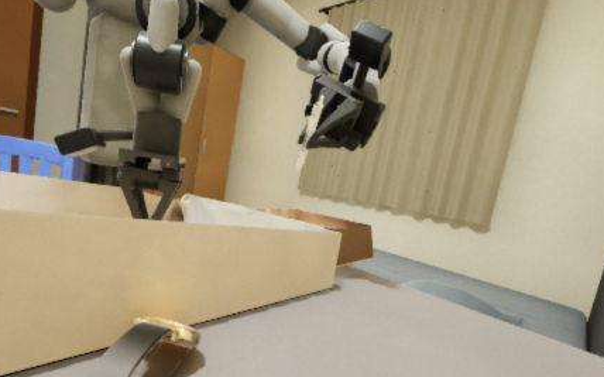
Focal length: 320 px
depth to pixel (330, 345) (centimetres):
26.1
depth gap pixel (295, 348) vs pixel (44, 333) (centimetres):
9.1
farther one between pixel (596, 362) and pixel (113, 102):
pixel (113, 102)
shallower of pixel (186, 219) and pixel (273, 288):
pixel (273, 288)
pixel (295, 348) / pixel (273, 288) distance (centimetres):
7.8
